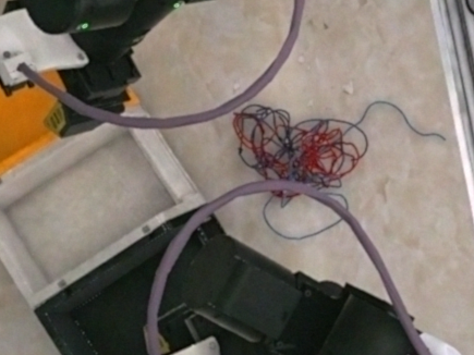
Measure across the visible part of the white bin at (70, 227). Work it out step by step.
True size ≈ 12.1 cm
Edges: (50, 143), (117, 253)
Size in pixels = √((117 - 50)² + (253 - 143)²) = 129 px
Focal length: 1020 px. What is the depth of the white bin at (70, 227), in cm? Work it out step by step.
Distance = focal length · true size / size in pixels = 1020 · 12.1 / 129 = 95.7 cm
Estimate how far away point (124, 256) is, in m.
0.934
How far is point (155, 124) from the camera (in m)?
0.654
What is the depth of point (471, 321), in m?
1.021
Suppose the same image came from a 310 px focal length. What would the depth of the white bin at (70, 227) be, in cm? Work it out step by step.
Distance = focal length · true size / size in pixels = 310 · 12.1 / 129 = 29.1 cm
